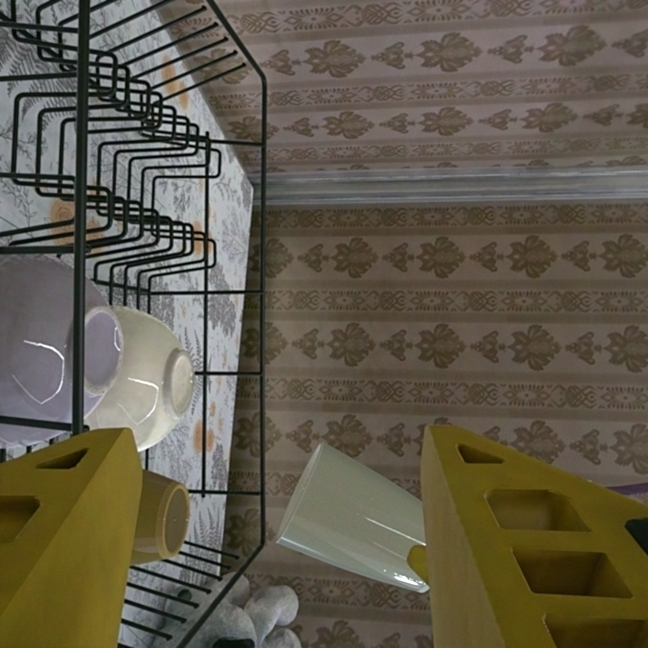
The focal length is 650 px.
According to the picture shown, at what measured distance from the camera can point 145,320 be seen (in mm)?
481

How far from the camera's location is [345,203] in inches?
41.81

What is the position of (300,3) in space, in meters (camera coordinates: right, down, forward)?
(-0.025, -0.340, 0.692)

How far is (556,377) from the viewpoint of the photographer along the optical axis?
0.941m

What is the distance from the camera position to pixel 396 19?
27.97 inches

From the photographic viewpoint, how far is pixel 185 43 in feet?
2.490

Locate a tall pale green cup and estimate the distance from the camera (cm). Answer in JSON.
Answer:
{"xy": [377, 526], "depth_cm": 45.9}

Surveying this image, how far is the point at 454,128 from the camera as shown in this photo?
2.978ft

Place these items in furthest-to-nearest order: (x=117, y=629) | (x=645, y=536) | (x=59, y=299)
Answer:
(x=59, y=299) > (x=117, y=629) > (x=645, y=536)

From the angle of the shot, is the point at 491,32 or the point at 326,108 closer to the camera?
the point at 491,32

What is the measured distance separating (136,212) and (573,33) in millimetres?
509

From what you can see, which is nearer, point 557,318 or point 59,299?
point 59,299

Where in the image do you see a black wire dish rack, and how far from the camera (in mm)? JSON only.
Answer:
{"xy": [78, 393], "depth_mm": 297}

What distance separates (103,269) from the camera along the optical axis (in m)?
0.552

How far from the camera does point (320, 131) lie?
93.2cm

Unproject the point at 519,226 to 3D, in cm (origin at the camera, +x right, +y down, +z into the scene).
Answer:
(30.1, -15.0, 100.7)

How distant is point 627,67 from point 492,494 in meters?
0.821

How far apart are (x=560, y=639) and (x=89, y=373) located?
1.092 feet

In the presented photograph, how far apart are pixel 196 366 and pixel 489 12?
1.672 ft
